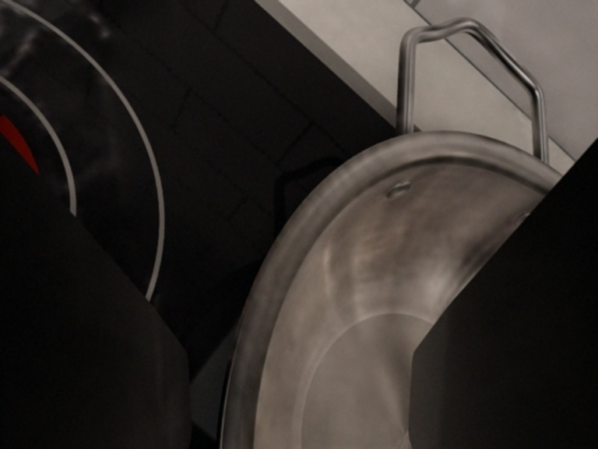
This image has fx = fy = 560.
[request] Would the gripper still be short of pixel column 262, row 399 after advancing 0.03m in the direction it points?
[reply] no
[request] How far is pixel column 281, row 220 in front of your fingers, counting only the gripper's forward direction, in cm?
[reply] 4.7cm
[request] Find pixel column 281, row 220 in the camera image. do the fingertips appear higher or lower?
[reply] lower
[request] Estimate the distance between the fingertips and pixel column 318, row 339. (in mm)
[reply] 33mm
